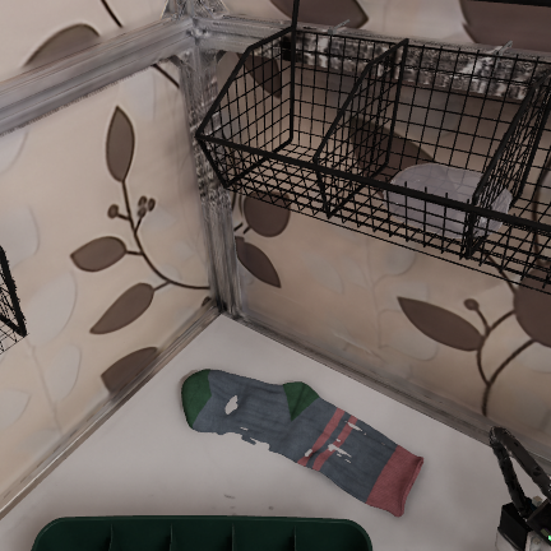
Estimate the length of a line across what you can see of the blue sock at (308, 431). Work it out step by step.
Actual size ≈ 29.6 cm
Edges: (186, 379), (416, 478)
Size in the image = sqrt((416 - 186)^2 + (478 - 379)^2) = 250 px
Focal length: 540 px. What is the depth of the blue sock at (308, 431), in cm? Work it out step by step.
Depth = focal length * actual size / size in the image = 540 * 29.6 / 250 = 63.9 cm
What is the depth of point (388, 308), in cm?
71.6
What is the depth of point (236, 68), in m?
0.476
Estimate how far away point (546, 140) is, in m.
0.479
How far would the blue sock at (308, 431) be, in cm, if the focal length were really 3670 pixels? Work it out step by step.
Depth = focal length * actual size / size in the image = 3670 * 29.6 / 250 = 434.5 cm
